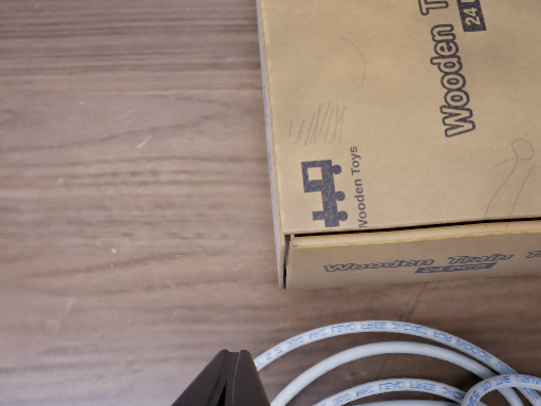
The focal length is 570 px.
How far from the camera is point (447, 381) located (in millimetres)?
243

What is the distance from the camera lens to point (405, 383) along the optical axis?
0.231 m

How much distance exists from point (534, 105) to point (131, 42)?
19.6cm

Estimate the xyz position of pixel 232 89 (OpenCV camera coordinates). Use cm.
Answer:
(-1.9, -5.7, 28.9)

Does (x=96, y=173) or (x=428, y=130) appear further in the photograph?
(x=96, y=173)

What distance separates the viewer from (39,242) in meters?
0.261

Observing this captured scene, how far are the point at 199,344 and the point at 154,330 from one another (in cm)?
2.0

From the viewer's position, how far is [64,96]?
0.287 metres

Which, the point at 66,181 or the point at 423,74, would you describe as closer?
the point at 423,74

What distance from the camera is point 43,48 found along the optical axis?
296 mm

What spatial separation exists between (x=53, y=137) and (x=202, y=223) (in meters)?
0.086

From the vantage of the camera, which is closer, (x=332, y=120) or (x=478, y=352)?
(x=332, y=120)

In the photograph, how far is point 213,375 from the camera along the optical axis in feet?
0.299

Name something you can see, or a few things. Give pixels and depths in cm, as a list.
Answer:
- white ethernet cable (437,335): 24.2 cm

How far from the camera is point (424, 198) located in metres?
0.199

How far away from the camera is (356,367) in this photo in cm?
24.4

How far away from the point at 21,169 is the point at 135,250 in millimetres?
70

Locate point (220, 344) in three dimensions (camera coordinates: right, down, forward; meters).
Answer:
(-0.022, 0.061, 0.247)
